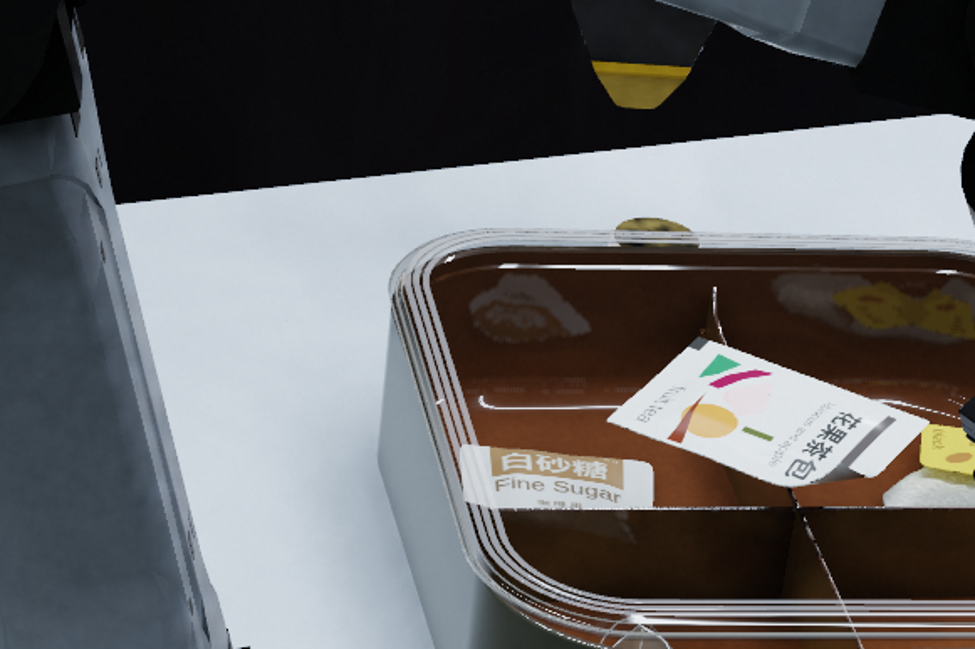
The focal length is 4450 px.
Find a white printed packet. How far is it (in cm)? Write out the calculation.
Position in the image: (799, 436)
Endpoints: (653, 379), (887, 466)
Size in pixels = sqrt((887 - 653)**2 + (466 - 379)**2) = 250 px
True size ~ 8.6 cm
Distance = focal length * true size / size in pixels = 4450 * 8.6 / 250 = 153.1 cm
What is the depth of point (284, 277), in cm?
166.3
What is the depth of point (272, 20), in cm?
266.7
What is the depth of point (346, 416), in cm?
158.3
